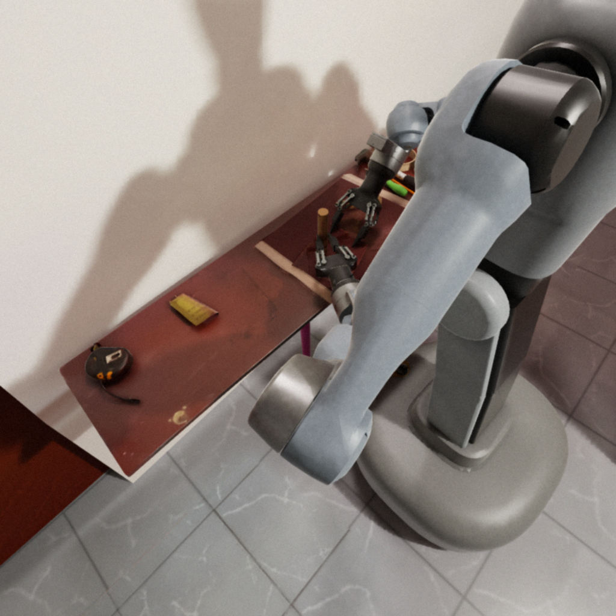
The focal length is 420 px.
is the curled yellow sandpaper at <181, 304> nearer to camera compared to the surface at <276, 568> yes
the camera and the surface at <422, 604> less than 3 m apart? yes
How far away from the viewer does the surface at <229, 396> sit? (in metres) Reply in plain English. Looking through the camera, the surface at <229, 396> is about 1.55 m away.
Depth to the surface at <246, 408>, please. (in metres) Reply in plain English. The surface at <246, 408> is at a depth of 1.52 m.
between the surface at <385, 288> and the surface at <185, 579> which is further from camera
Reply in plain English. Of the surface at <385, 288> and the surface at <185, 579>, the one with the larger depth is the surface at <185, 579>.
How far does the camera sit from the surface at <538, 579>? (in metres) Reply in plain English. Along the camera's viewing axis, the surface at <538, 579> is 1.19 m out.
What's the as-the-crow-flies distance from the surface at <385, 288> to the curled yellow sandpaper at <181, 304>? (in metres) Reply in plain English. In the real scene, the surface at <385, 288> and the curled yellow sandpaper at <181, 304> are separated by 0.65 m, point to point.
